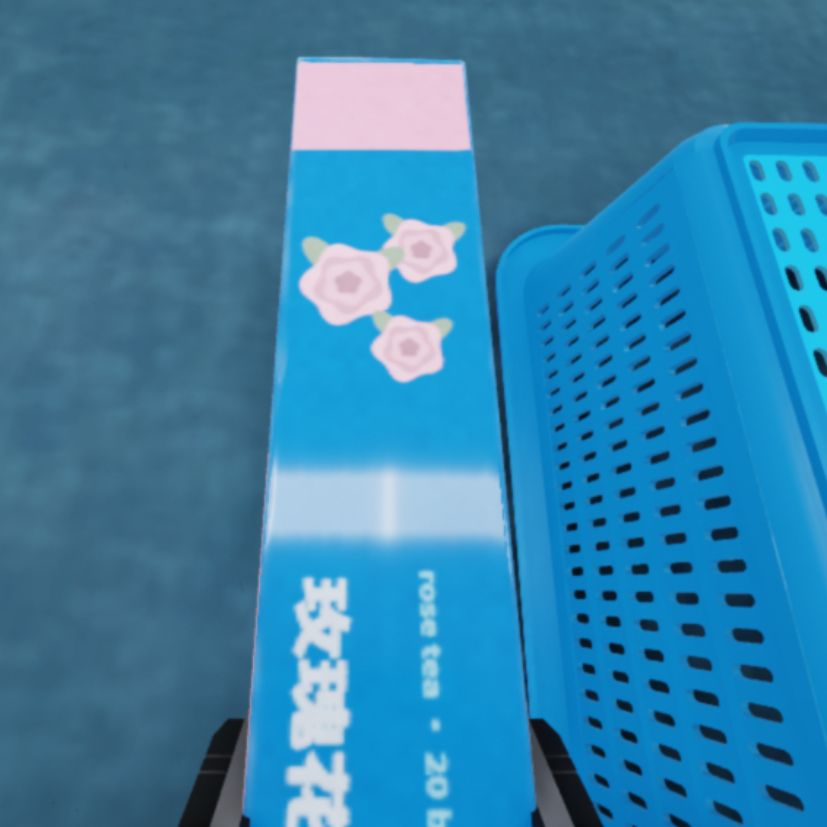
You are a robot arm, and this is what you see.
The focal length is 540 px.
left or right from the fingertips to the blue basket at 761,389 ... right
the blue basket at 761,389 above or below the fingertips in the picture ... above
